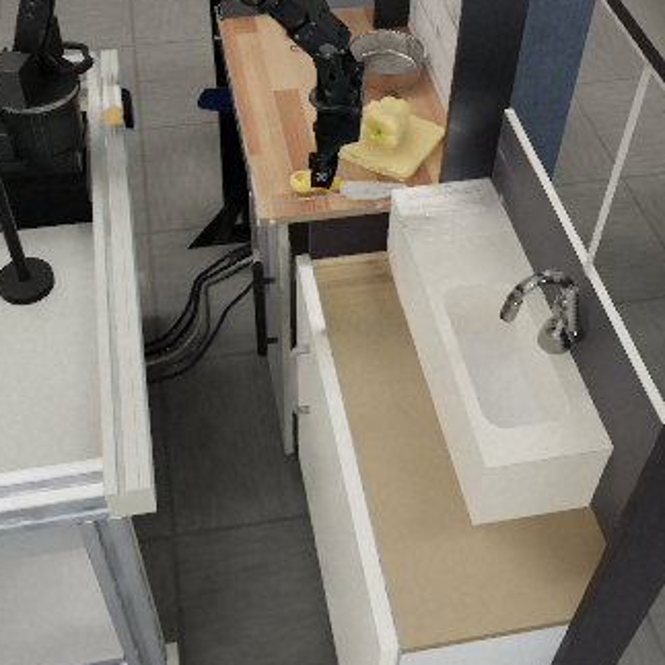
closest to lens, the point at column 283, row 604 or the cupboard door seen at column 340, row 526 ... The cupboard door seen at column 340, row 526.
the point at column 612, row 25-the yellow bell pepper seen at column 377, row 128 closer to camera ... The yellow bell pepper seen at column 377, row 128.
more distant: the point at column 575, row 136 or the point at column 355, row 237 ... The point at column 575, row 136.
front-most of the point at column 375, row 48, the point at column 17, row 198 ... The point at column 17, row 198.
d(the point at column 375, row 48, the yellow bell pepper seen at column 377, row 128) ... 0.2 meters.
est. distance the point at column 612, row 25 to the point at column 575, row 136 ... 0.4 meters.
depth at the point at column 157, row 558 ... 1.3 meters.
